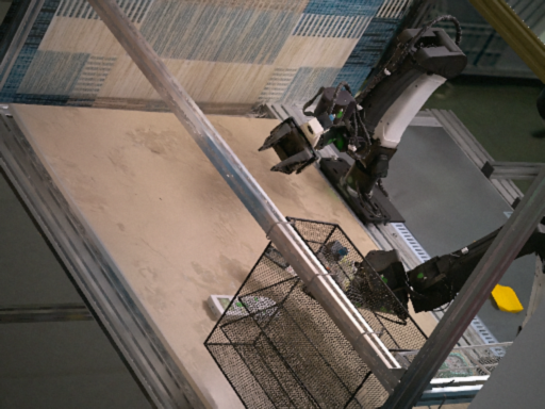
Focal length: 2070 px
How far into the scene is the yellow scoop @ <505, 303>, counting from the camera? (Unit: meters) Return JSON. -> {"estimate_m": 4.32}
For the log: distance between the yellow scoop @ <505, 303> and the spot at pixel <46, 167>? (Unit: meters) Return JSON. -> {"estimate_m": 1.03}
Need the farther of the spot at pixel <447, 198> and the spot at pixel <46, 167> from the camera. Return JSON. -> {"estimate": "spot at pixel <447, 198>"}
